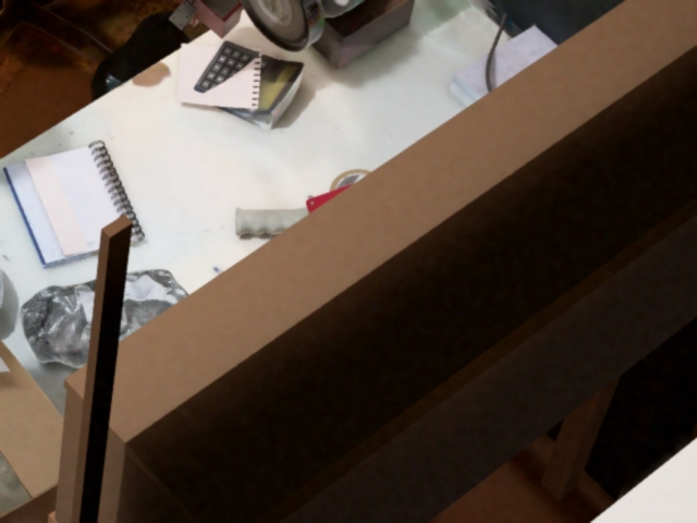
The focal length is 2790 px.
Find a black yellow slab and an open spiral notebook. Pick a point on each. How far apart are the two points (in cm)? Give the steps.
Black yellow slab: at (279, 74), depth ≈ 456.6 cm
Open spiral notebook: at (86, 192), depth ≈ 440.4 cm
Offset across the image ≈ 35.9 cm
Depth offset = 456.6 - 440.4 = 16.2 cm
Distance = sqrt(offset across the image^2 + depth offset^2) = sqrt(35.9^2 + 16.2^2) = 39.4 cm
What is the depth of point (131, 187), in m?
4.441
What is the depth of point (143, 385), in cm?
338.8
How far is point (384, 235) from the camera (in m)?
3.563
